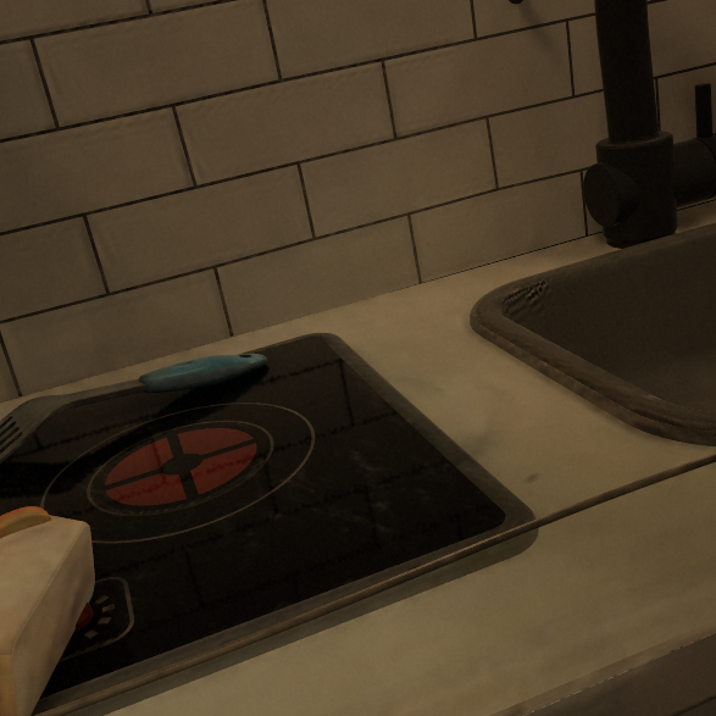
How far off is the spatula @ (178, 375) from whoever took this picture?
=> approx. 13.6 in
How far off is the tap lever @ (703, 109) from whoever took this picture?
=> approx. 17.1 in
How far off is the spot at (267, 321) from whoever took this picture?
=> approx. 16.8 in
How far off is the spot at (501, 88) from whoever took this picture?
=> approx. 17.0 in
